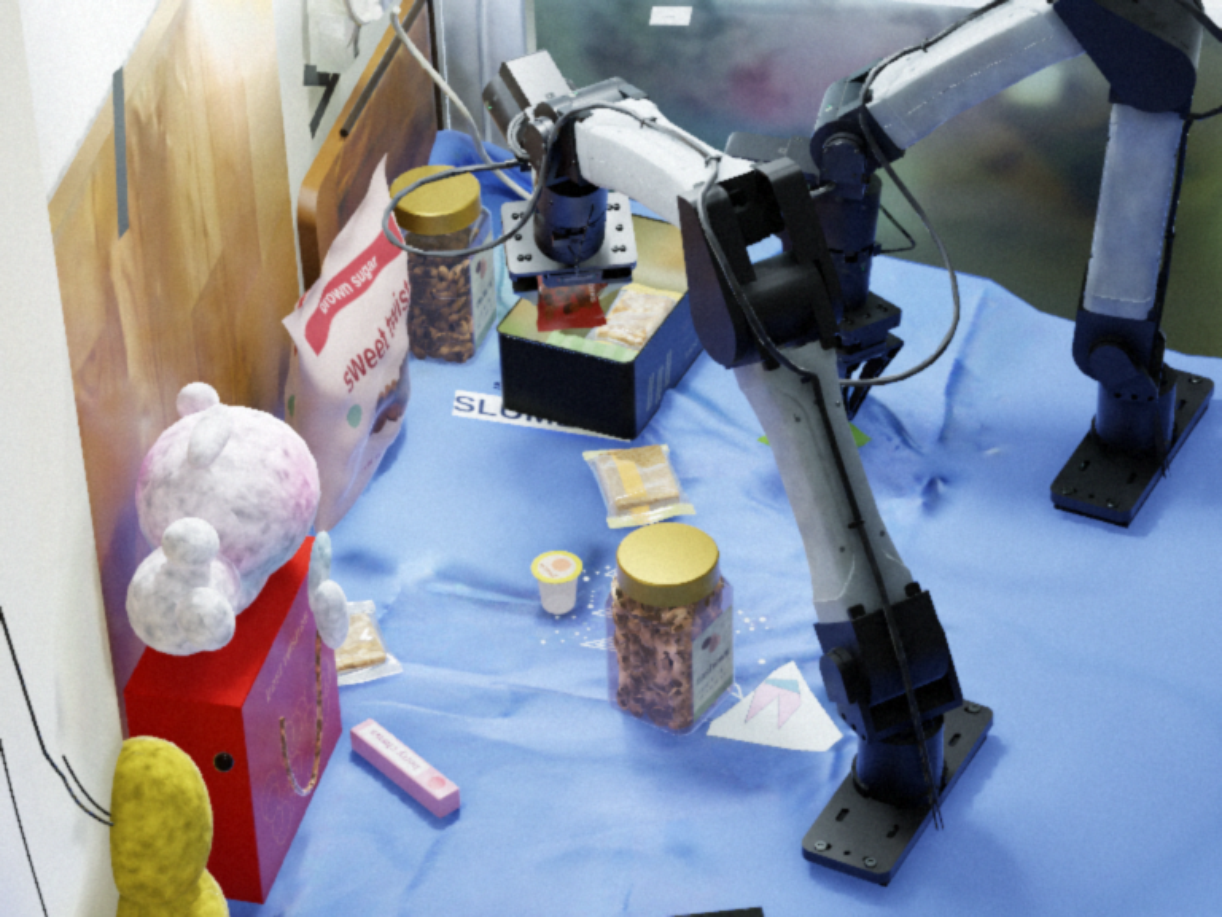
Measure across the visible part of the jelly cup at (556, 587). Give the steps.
Physical size ≈ 4.9 cm
Endpoints: (556, 550), (556, 614)
Size in the image = 614 - 550 = 64 px
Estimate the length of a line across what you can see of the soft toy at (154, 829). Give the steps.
Physical size ≈ 7.1 cm
Endpoints: (110, 834), (213, 823)
Size in the image = sqrt((213 - 110)^2 + (834 - 823)^2) = 104 px
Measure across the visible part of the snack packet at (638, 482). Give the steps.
Physical size ≈ 6.4 cm
Endpoints: (599, 491), (676, 474)
Size in the image = sqrt((676 - 599)^2 + (491 - 474)^2) = 79 px
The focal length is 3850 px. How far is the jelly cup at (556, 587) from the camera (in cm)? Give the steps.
Distance = focal length * physical size / size in the image = 3850 * 4.9 / 64 = 294.8 cm
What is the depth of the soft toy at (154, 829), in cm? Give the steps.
Distance = focal length * physical size / size in the image = 3850 * 7.1 / 104 = 262.8 cm
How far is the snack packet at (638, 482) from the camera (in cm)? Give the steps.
Distance = focal length * physical size / size in the image = 3850 * 6.4 / 79 = 311.9 cm
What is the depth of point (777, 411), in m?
2.717
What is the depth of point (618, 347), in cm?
322.0
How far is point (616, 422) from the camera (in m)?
3.167
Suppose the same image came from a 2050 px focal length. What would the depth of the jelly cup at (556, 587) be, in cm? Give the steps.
Distance = focal length * physical size / size in the image = 2050 * 4.9 / 64 = 157.0 cm
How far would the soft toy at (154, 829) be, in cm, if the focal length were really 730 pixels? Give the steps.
Distance = focal length * physical size / size in the image = 730 * 7.1 / 104 = 49.8 cm
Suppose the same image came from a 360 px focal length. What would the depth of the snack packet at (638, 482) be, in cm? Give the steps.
Distance = focal length * physical size / size in the image = 360 * 6.4 / 79 = 29.2 cm
